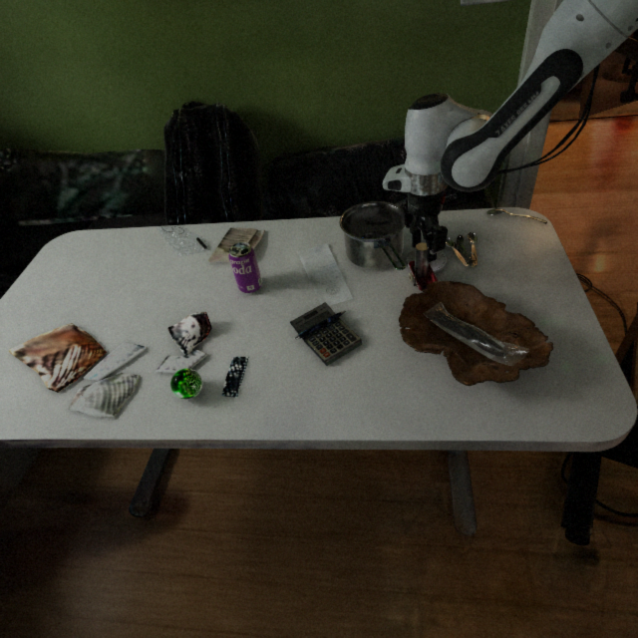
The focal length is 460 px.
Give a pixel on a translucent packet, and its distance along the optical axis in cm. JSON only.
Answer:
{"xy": [481, 344], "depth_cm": 94.7}

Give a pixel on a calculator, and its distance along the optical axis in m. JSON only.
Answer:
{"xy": [330, 346], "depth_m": 1.019}

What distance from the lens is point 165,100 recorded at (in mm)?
1800

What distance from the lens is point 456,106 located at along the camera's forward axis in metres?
0.841

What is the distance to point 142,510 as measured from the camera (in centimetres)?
155.3

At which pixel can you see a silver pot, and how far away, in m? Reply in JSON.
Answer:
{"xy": [380, 224], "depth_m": 1.287}

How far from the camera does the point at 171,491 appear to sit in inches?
64.19

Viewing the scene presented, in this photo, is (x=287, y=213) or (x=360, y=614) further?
(x=287, y=213)

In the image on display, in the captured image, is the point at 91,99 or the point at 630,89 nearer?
the point at 630,89

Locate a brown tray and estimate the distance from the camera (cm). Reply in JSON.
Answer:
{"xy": [486, 318], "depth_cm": 101.6}

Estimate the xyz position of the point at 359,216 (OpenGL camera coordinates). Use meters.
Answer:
(0.110, 0.279, -1.265)

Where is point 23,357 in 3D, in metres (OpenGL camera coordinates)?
(-0.713, -0.093, -1.117)

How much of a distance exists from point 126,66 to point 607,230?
7.649 ft

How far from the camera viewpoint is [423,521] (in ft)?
4.794

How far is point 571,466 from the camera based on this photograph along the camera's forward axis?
1404 millimetres

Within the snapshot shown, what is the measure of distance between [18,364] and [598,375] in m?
1.291

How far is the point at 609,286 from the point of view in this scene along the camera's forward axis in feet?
6.836

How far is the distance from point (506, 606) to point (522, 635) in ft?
0.233

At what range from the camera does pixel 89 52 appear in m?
1.707

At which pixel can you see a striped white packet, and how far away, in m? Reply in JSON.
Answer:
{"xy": [93, 398], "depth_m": 1.004}

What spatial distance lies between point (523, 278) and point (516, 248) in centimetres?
11.9

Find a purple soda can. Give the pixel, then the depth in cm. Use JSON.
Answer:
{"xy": [241, 263], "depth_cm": 112.7}

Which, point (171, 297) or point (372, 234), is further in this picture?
point (372, 234)
